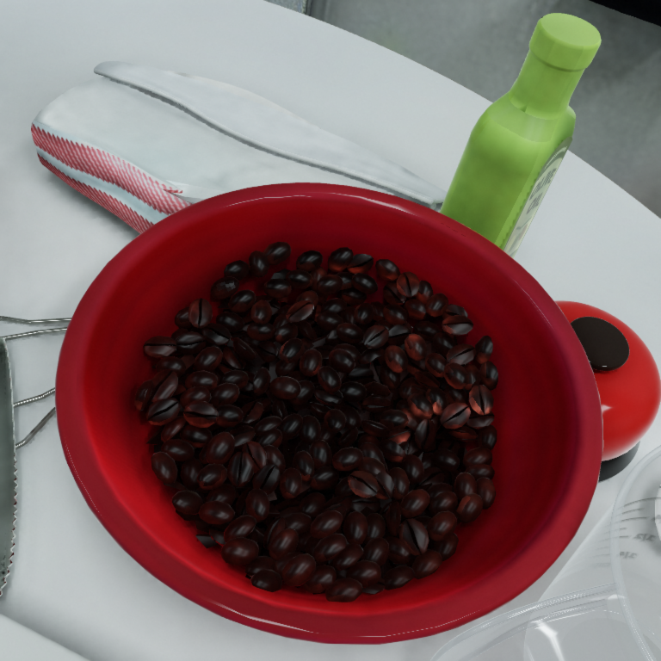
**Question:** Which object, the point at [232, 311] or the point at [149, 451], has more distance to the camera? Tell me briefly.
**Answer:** Probably the point at [232, 311].

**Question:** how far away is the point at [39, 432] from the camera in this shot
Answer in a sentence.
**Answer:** I'd estimate 247 mm.

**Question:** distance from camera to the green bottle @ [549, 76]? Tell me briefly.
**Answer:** 239 mm from the camera.

